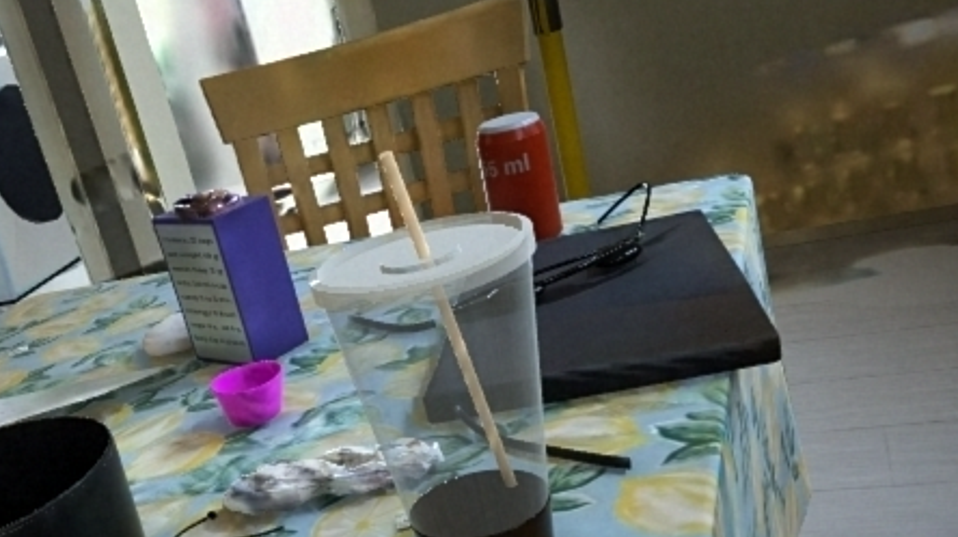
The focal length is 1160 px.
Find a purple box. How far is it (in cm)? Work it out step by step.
Position in the image: (210, 281)
Opposite edges: (174, 293), (286, 261)
Size in the image = √((286 - 174)² + (293 - 261)²) = 116 px
True size ≈ 11.0 cm
Distance = focal length × true size / size in the image = 1160 × 11.0 / 116 = 110.0 cm
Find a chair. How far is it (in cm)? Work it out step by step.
Position in the image: (307, 76)
Opposite edges: (242, 174), (526, 93)
Size in the image = √((526 - 242)² + (174 - 93)²) = 295 px
True size ≈ 37.3 cm
Distance = focal length × true size / size in the image = 1160 × 37.3 / 295 = 146.7 cm
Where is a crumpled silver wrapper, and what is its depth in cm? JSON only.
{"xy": [320, 475], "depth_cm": 73.8}
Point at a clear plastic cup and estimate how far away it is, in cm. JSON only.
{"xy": [493, 520], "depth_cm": 57.1}
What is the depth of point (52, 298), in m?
1.493
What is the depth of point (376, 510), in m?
0.717
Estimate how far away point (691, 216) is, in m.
1.020
